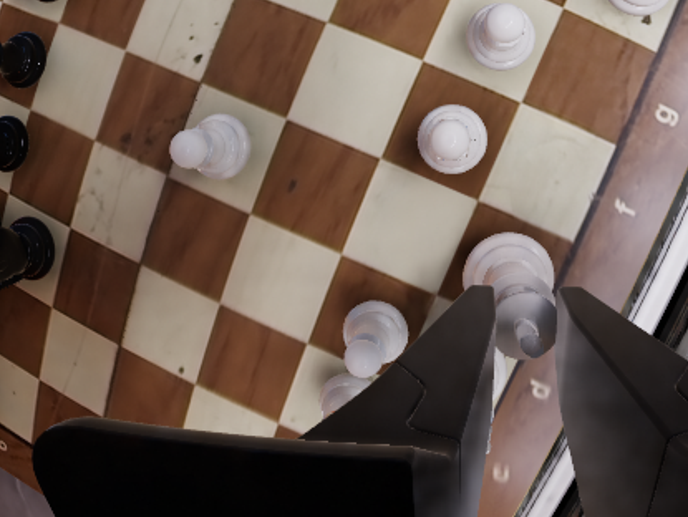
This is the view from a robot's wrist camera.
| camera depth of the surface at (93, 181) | 0.17 meters. |
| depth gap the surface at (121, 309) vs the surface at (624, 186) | 0.03 meters. |
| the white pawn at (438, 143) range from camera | 0.13 meters. |
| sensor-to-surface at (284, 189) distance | 0.16 meters. |
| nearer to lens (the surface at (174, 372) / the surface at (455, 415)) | The surface at (455, 415). |
